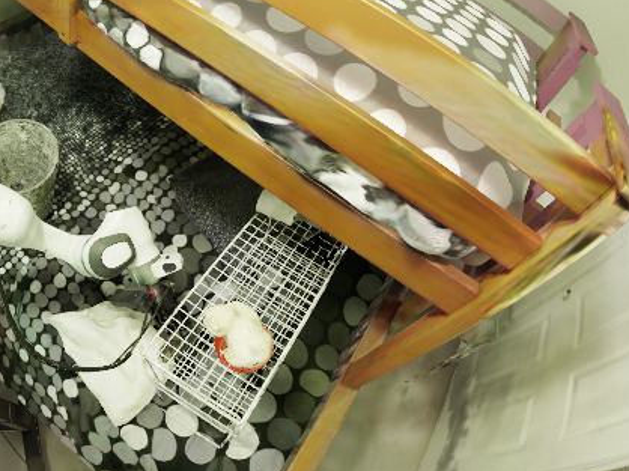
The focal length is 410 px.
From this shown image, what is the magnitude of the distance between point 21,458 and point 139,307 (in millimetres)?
1356

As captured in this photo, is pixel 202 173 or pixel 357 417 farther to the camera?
pixel 357 417

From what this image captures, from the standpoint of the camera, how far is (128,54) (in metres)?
0.693

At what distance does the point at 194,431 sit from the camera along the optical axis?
1.033 meters

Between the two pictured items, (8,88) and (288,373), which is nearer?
(288,373)

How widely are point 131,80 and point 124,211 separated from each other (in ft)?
0.907

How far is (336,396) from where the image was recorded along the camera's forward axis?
3.515 ft

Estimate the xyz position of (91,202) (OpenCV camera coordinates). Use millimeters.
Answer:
(-772, -96, 1266)

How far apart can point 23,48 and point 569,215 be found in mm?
2206

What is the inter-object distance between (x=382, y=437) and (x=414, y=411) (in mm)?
246

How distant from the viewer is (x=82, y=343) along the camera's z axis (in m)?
0.964

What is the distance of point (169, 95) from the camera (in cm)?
70.9

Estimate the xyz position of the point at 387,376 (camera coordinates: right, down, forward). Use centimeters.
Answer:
(39.2, 78.6, 214.4)

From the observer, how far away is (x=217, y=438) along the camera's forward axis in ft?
3.411

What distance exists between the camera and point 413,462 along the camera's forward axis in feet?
6.261

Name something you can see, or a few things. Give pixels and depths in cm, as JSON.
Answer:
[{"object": "cream plush bear", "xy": [218, 319], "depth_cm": 76.0}]

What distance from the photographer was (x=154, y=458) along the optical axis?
0.971 m

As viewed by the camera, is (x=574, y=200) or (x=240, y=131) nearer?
(x=574, y=200)
